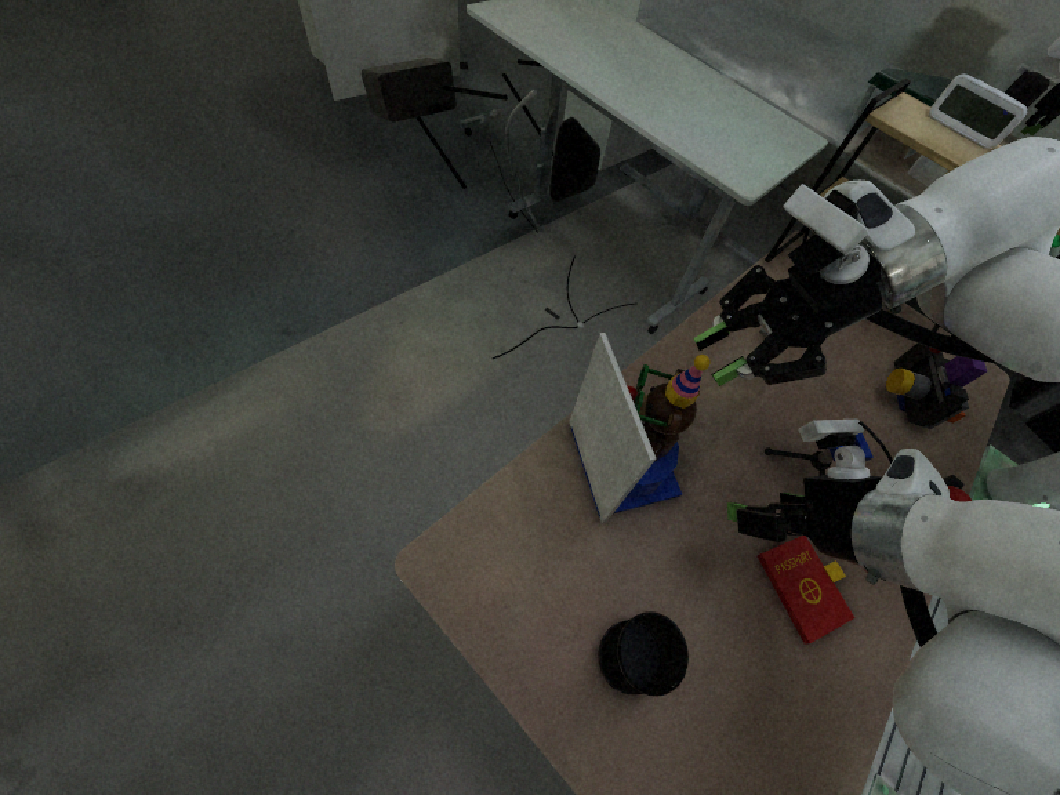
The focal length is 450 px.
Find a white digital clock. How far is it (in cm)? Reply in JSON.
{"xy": [977, 106], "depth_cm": 79.1}
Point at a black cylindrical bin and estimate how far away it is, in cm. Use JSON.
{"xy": [641, 642], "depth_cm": 57.0}
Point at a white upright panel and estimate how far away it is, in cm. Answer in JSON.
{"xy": [631, 456], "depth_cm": 50.6}
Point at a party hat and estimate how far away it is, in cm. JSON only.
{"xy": [686, 392], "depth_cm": 52.4}
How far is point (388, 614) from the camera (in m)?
1.265
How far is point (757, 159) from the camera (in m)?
1.379
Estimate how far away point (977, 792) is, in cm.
29.7
